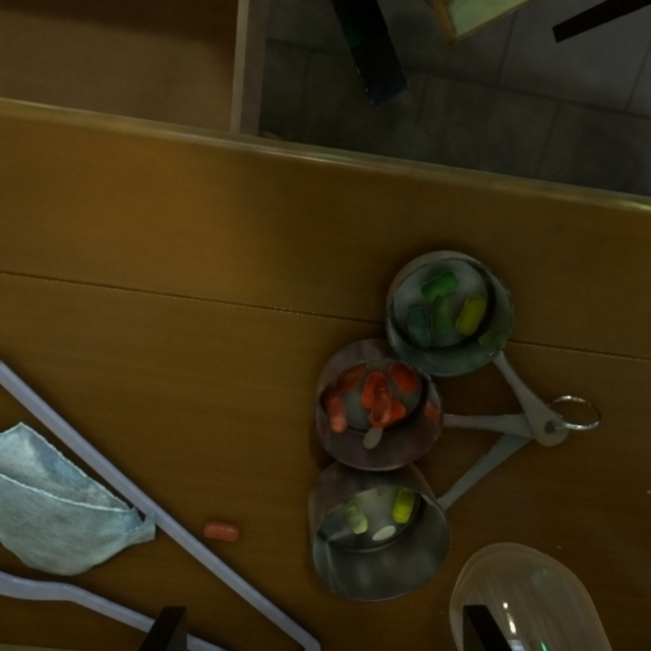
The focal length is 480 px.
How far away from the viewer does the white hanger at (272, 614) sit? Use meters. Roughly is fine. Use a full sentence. The depth of the white hanger at (272, 614) is 0.35 m.
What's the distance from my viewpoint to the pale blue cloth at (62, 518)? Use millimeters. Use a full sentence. The pale blue cloth at (62, 518) has a depth from the camera of 297 mm.
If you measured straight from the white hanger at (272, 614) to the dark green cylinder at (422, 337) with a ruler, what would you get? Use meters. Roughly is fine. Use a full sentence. The Euclidean distance from the white hanger at (272, 614) to the dark green cylinder at (422, 337) measures 0.24 m.
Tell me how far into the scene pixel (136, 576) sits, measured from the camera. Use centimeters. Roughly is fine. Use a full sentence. The range from the camera to pixel (136, 576) is 35 cm.
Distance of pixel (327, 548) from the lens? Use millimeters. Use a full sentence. From the lens, pixel (327, 548) is about 313 mm away.
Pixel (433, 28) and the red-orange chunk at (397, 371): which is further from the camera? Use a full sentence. Of the pair pixel (433, 28) and the red-orange chunk at (397, 371), the one farther out is pixel (433, 28).
